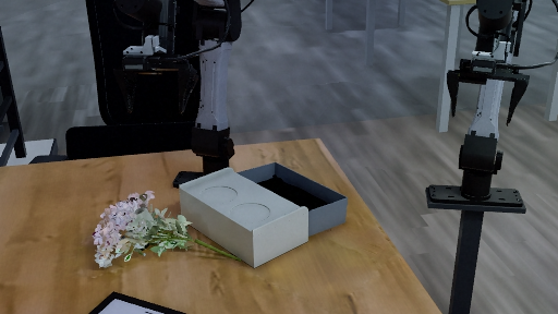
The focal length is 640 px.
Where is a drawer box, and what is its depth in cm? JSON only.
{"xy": [259, 227], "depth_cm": 117.8}
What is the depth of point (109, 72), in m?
2.225
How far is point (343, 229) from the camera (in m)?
1.331
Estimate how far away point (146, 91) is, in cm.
228.4
